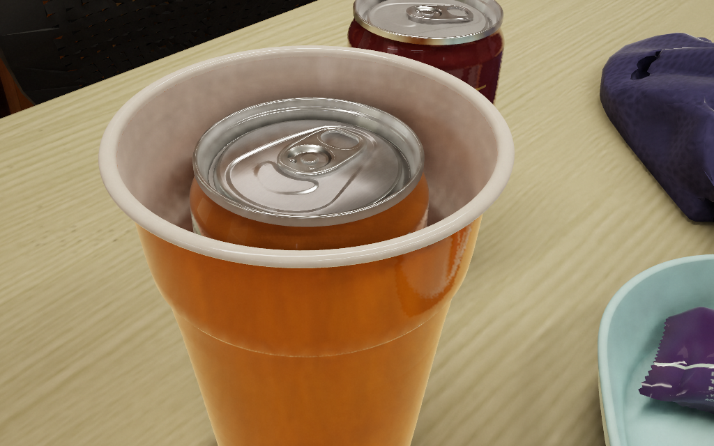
Question: Give me the depth of the surface at (226, 366).
(A) 9.0cm (B) 17.2cm
Answer: B

Question: Which lies at the greater depth: the surface at (3, 243) or the surface at (341, 62)?
(A) the surface at (341, 62) (B) the surface at (3, 243)
Answer: B

Question: Is the surface at (61, 114) more than 70cm from where the picture was taken?
(A) Yes (B) No
Answer: B

